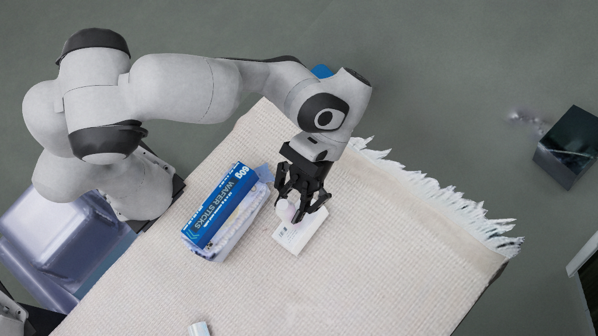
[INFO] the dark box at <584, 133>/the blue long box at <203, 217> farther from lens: the dark box
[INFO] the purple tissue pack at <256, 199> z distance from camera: 1.48 m
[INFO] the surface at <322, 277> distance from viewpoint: 1.47 m
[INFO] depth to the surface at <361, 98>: 1.25 m
